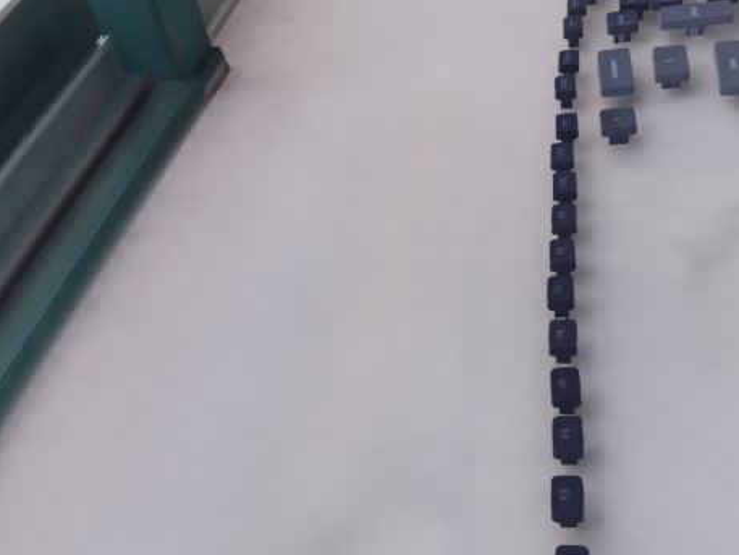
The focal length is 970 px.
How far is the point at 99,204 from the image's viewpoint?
0.460m

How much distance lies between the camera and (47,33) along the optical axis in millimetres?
524

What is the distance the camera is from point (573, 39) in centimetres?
51.1

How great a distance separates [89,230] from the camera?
1.463ft

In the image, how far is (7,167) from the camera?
451 millimetres

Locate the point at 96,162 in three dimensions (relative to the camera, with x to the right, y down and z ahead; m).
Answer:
(-0.137, -0.057, 0.484)

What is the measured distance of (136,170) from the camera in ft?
1.560

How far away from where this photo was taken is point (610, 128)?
0.437 metres

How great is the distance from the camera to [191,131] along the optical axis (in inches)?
20.52

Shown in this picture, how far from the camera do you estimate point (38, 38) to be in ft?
1.694

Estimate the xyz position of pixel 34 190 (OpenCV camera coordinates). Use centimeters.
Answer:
(-16.4, -4.3, 47.2)

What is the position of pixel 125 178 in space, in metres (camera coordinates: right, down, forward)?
(-0.120, -0.048, 0.472)
